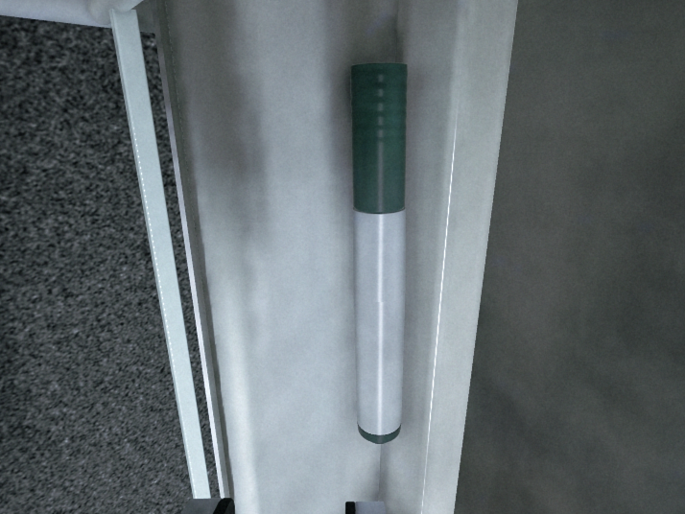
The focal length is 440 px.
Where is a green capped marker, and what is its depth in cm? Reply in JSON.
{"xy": [375, 235], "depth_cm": 13.8}
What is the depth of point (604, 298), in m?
0.398
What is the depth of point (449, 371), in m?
0.164
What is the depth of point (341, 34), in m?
0.126
